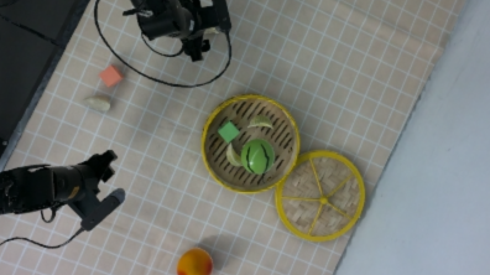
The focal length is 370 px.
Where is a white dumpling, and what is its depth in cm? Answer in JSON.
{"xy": [95, 100], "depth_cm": 81.6}
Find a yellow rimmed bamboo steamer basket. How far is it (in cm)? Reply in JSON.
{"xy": [217, 171], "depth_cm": 84.6}
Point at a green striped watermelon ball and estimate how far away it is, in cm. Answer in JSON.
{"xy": [255, 160], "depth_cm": 78.2}
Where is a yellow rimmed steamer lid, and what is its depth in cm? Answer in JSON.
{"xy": [317, 207], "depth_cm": 86.9}
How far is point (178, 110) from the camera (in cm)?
85.8
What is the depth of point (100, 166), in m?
0.685
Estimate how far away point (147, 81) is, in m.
0.850
